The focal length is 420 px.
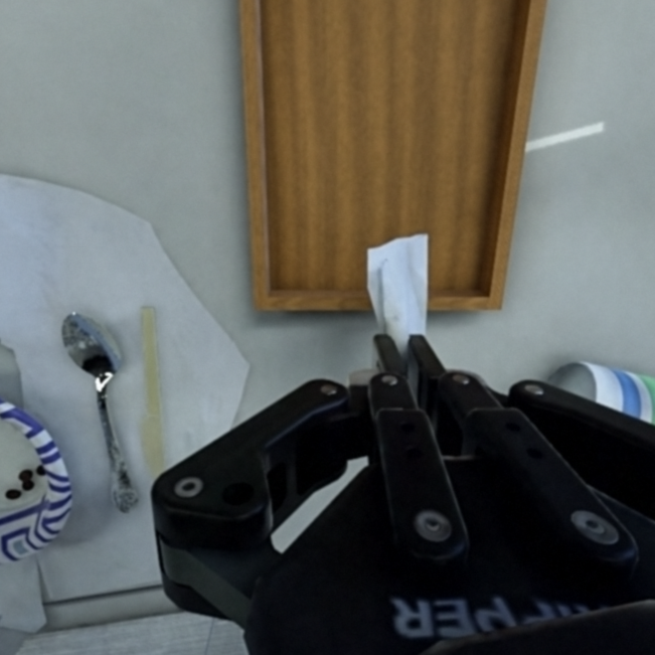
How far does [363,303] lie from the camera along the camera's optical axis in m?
0.254

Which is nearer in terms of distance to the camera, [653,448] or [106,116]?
[653,448]

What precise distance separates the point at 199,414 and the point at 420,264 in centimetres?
19.4

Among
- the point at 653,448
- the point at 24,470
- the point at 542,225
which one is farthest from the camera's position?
the point at 24,470

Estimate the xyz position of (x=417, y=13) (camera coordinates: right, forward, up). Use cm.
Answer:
(4.7, 21.9, 16.6)

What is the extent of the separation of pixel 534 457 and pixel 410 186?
19.7 centimetres

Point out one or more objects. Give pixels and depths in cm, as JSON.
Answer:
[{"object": "napkin", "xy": [398, 270], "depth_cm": 18.2}]

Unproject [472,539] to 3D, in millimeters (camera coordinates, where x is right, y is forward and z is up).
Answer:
(25, 74, -36)

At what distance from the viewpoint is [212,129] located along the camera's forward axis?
241 millimetres

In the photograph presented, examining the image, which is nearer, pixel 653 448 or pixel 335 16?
pixel 653 448

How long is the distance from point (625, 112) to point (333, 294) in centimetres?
19.8

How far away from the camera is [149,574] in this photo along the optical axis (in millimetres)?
354

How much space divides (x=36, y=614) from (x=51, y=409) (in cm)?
20.5

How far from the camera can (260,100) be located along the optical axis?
22.0 cm

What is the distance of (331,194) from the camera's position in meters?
0.248

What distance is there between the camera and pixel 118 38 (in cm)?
22.4

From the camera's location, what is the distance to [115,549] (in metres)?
0.343

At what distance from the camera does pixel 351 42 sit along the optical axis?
222mm
